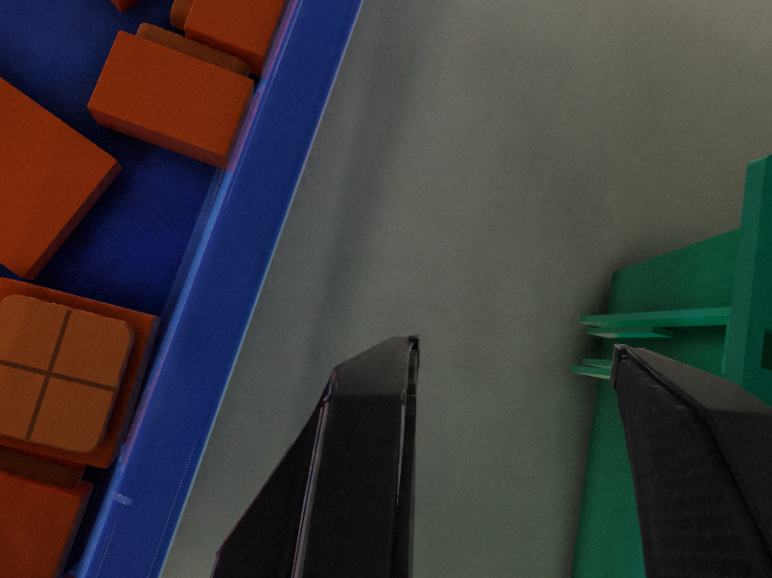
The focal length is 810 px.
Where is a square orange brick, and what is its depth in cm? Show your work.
Position in the image: (83, 349)
Opposite edges: (34, 452), (74, 295)
Span in pixels = sqrt((74 - 34)^2 + (452 - 295)^2) = 162 px
True span ≈ 3.2 cm
Depth = focal length * true span / span in pixels = 810 * 3.2 / 162 = 16.0 cm
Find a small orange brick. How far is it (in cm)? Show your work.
Position in the image: (146, 86)
Opposite edges: (154, 144), (193, 40)
Span in pixels = sqrt((193 - 154)^2 + (144 - 40)^2) = 111 px
True span ≈ 2.6 cm
Depth = focal length * true span / span in pixels = 810 * 2.6 / 111 = 19.0 cm
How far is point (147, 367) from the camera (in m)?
0.19
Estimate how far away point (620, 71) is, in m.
0.22
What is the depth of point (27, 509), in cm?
16.4
